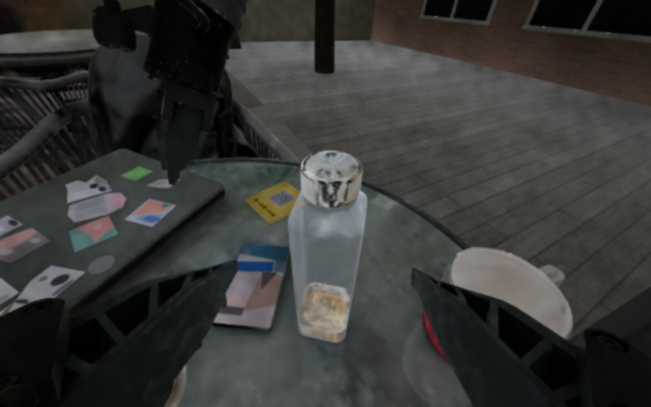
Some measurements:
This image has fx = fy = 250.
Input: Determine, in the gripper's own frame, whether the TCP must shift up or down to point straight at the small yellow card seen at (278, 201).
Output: Shift down.
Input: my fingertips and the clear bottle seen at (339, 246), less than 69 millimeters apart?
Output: yes
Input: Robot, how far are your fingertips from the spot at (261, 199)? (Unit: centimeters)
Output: 31.8 centimeters in a straight line.
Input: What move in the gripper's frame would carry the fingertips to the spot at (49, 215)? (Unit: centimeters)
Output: The fingertips will meet the spot at (49, 215) after a gripper-frame move of 37.1 centimeters to the left, 2.5 centimeters down and 21.0 centimeters forward.
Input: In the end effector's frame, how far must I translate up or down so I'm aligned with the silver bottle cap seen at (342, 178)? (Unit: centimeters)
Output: The gripper should go 4.6 centimeters up.
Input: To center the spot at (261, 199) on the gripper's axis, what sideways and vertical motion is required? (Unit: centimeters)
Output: Shift 10.9 centimeters to the left and 2.1 centimeters down.
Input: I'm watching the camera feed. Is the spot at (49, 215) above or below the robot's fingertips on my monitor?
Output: The spot at (49, 215) appears above the robot's fingertips in the camera image.
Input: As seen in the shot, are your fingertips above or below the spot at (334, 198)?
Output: The fingertips appear below the spot at (334, 198) in the shot.
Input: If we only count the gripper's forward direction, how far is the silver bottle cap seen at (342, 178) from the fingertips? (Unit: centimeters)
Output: Estimated 2.8 centimeters.
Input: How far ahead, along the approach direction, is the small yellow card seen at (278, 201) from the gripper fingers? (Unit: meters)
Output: Approx. 0.295 meters.
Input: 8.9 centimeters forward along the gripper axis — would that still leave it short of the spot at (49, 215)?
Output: yes
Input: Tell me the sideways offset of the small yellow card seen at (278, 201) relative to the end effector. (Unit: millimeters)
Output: Best guess: 81 millimeters to the left.
